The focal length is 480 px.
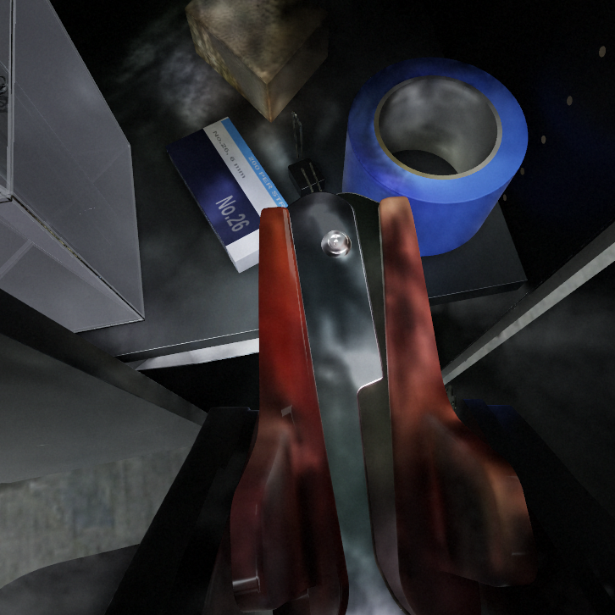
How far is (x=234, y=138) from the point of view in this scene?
0.362m

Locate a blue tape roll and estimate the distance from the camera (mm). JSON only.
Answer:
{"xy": [441, 91], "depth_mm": 321}

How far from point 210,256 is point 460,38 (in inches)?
10.44

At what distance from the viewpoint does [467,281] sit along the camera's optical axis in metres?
0.341

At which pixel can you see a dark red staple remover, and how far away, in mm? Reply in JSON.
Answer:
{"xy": [340, 392], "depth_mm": 59}

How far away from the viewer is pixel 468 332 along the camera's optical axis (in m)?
0.483

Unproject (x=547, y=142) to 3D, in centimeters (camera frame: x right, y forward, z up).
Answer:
(14.9, 29.4, 10.2)

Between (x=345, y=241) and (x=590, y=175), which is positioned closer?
(x=345, y=241)

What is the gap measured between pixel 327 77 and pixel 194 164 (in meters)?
0.144

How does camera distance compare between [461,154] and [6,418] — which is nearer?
[6,418]

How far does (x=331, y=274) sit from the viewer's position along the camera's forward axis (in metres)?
0.065

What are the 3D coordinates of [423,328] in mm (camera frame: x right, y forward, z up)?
(15, 61, -3)

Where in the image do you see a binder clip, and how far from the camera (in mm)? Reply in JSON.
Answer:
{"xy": [300, 174], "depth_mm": 359}

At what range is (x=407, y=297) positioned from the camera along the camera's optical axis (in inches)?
2.44

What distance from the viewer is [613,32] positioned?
22.6 cm

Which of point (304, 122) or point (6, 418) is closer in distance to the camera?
point (6, 418)

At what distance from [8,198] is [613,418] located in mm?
306

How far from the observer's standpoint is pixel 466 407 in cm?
6.3

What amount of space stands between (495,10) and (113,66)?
12.06 inches

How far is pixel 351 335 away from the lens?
0.202 feet
